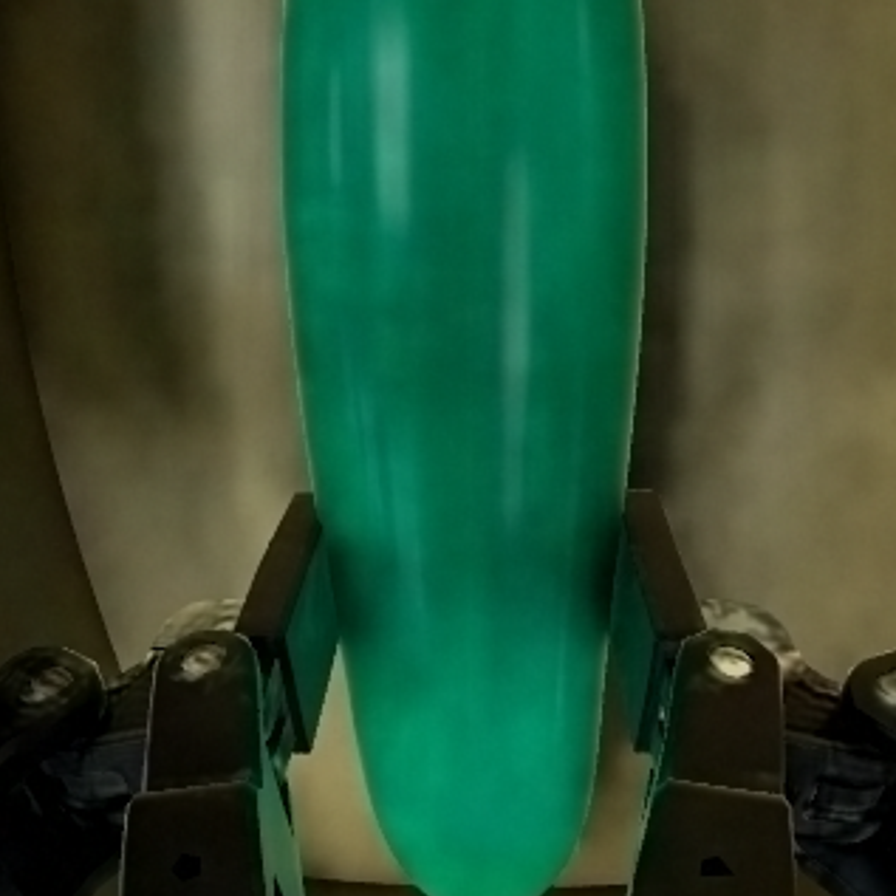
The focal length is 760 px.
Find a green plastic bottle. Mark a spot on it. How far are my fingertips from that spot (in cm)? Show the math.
Where the fingertips would meet: at (473, 535), depth ~ 12.4 cm
Green plastic bottle: at (408, 315), depth ~ 8.5 cm
Ahead = object depth - fingertip depth = 8.5 - 12.4 = -3.9 cm
Right of the fingertips ~ -0.6 cm
Down from the fingertips ~ -3.0 cm
Distance = sqrt(ahead**2 + right**2 + down**2) = sqrt((-3.9)**2 + (-0.6)**2 + (-3.0)**2) = 5.0 cm
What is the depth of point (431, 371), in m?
0.087
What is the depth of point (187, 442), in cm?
13.0
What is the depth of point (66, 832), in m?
0.077
